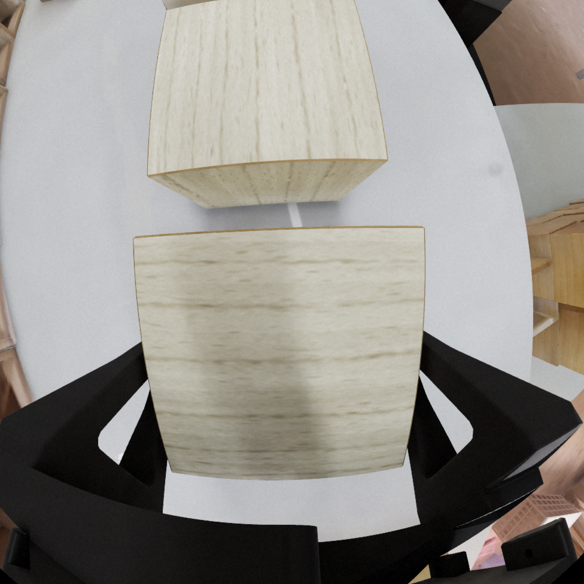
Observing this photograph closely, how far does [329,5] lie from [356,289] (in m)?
0.12

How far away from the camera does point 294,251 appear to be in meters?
0.07

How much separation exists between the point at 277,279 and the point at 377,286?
1.07 inches

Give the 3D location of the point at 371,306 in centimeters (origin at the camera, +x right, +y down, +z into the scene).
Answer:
(2.2, 0.4, 7.6)

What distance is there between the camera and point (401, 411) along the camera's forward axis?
0.08m

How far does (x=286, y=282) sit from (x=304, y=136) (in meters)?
0.05

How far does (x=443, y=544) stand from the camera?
56 millimetres

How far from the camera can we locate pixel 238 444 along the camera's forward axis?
0.08 metres

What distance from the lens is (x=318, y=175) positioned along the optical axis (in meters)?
0.10

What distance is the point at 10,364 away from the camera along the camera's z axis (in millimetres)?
170

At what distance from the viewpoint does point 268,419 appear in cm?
8.1

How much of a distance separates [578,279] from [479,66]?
812 mm

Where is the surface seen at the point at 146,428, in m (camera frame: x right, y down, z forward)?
(-0.051, 0.050, 0.086)

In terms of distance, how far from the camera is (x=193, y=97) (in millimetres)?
80
